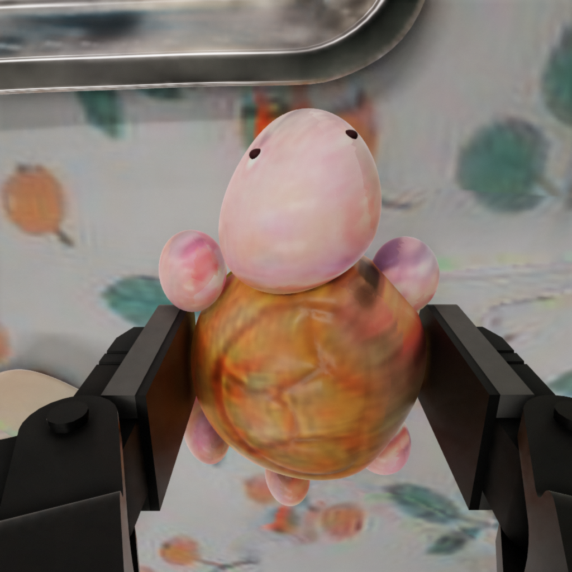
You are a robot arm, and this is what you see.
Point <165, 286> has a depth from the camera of 92 millimeters.
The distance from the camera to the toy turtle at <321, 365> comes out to 83 millimeters.
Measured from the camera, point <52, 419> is 61 millimeters away.
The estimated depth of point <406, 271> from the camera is 92 millimeters.
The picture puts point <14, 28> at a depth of 146 millimeters.
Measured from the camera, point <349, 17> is 138 millimeters away.
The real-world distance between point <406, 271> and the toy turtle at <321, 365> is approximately 25 millimeters.
